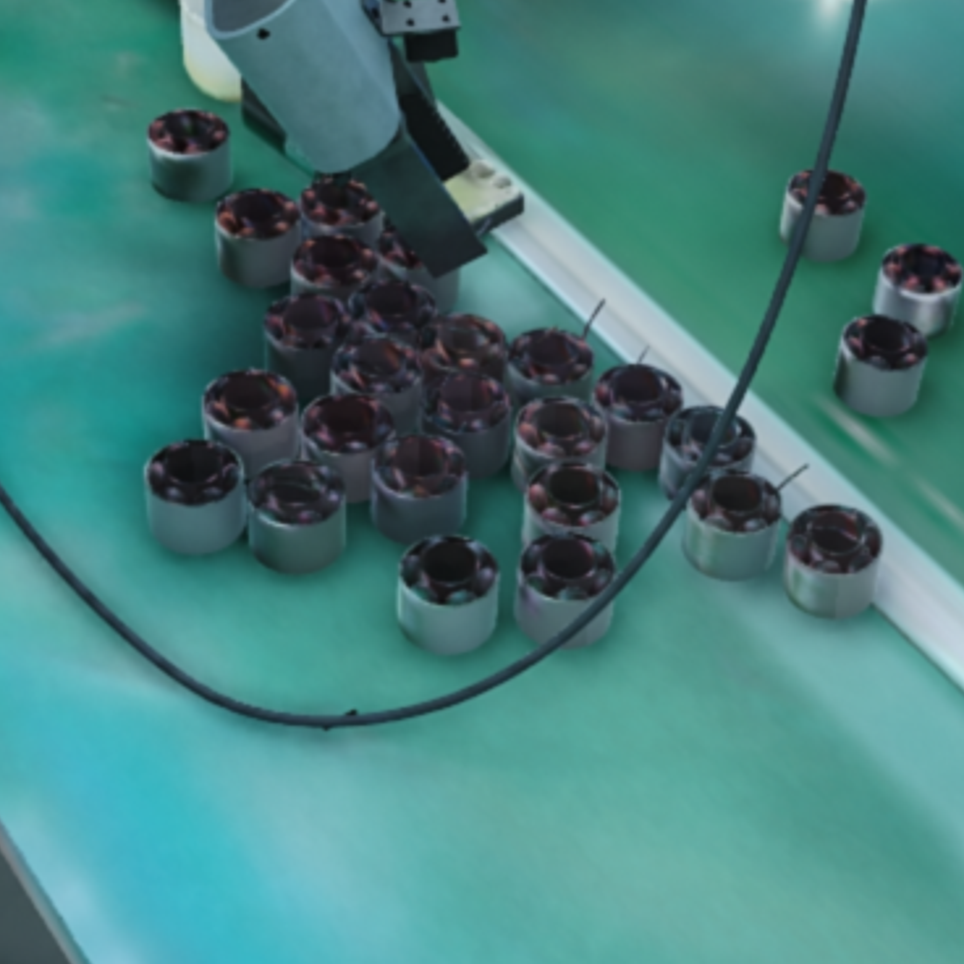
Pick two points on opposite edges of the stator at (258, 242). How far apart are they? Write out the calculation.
Actual size ≈ 5.3 cm
Opposite edges: (258, 188), (258, 287)
Size in the image = 287 - 188 = 99 px
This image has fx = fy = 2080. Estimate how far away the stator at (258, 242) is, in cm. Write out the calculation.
Distance from the camera = focal length · actual size / size in the image = 2080 · 5.3 / 99 = 111.4 cm
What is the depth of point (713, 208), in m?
1.200
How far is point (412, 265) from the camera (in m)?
1.090
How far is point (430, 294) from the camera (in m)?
1.069
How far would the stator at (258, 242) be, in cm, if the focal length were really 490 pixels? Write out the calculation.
Distance from the camera = focal length · actual size / size in the image = 490 · 5.3 / 99 = 26.2 cm
